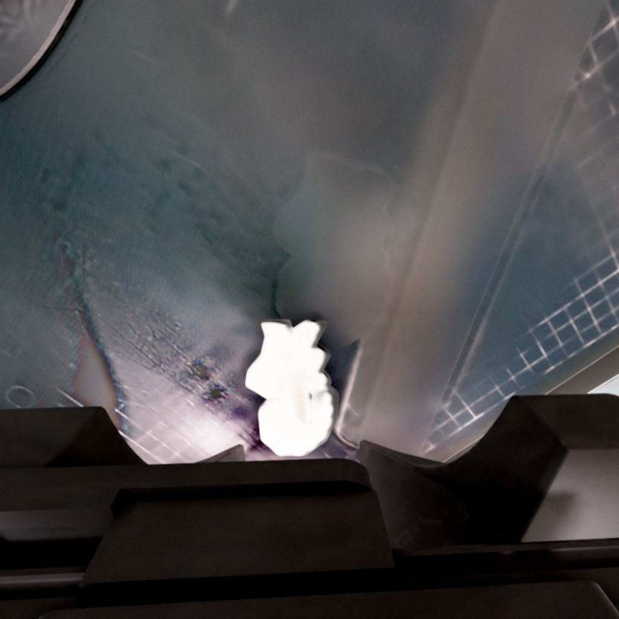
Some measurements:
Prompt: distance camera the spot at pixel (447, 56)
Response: 116 mm

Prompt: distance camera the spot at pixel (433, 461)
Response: 95 mm

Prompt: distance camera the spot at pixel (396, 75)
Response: 116 mm

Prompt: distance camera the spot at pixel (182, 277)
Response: 136 mm

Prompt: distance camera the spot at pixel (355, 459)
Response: 182 mm

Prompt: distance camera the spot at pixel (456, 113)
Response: 123 mm

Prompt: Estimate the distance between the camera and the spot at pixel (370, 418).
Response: 172 mm

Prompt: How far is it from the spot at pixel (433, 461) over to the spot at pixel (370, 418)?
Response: 79 mm

